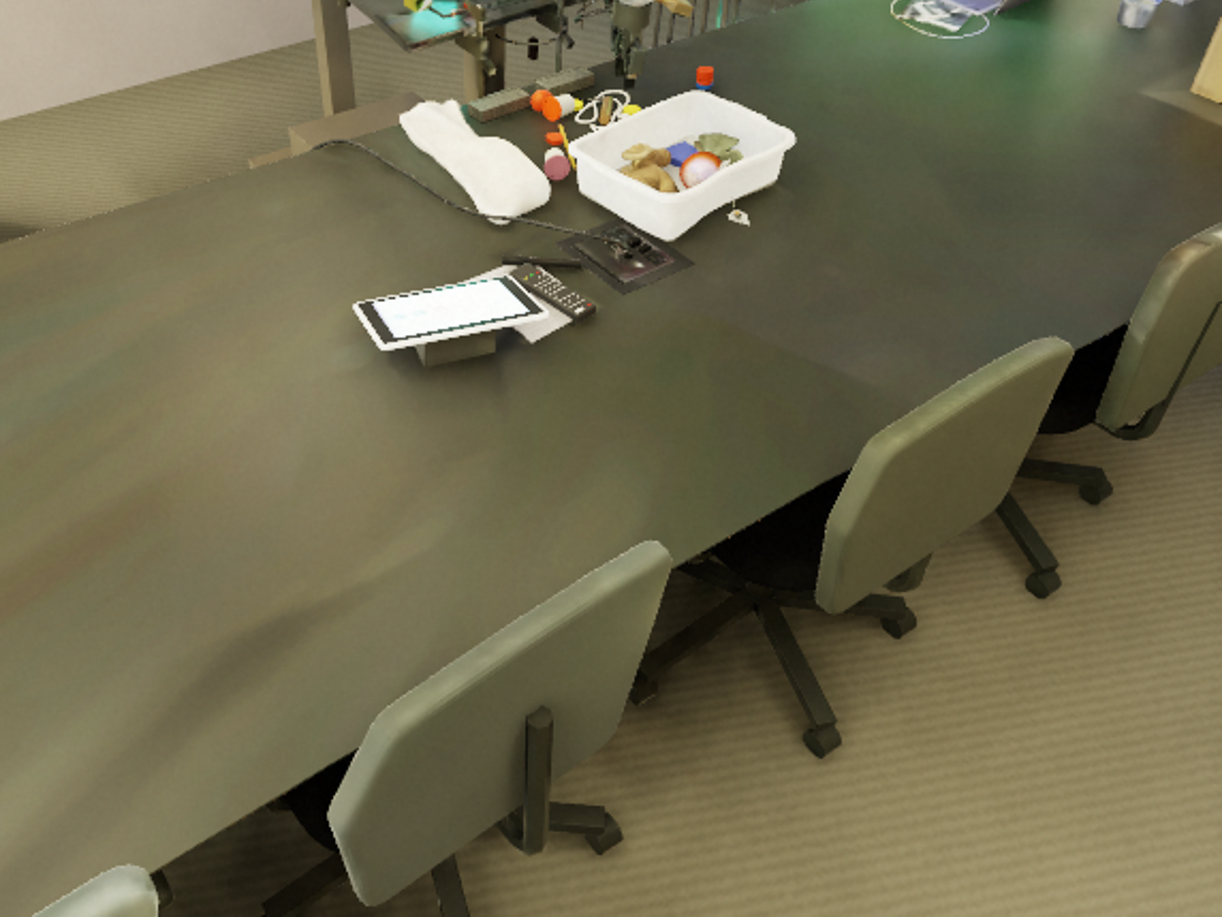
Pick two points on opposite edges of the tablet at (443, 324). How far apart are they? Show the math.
Real span ≈ 26.3 cm
Edges: (374, 338), (542, 306)
Apparent span = √((542 − 374)² + (338 − 306)²) = 171 px
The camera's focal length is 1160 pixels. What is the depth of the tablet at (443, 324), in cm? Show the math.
Depth = focal length × real span ÷ apparent span = 1160 × 26.3 ÷ 171 = 178.4 cm
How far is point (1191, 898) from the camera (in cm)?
192.8
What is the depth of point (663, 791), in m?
2.06
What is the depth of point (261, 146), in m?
3.75
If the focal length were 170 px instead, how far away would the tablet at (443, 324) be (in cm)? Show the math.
Depth = focal length × real span ÷ apparent span = 170 × 26.3 ÷ 171 = 26.1 cm
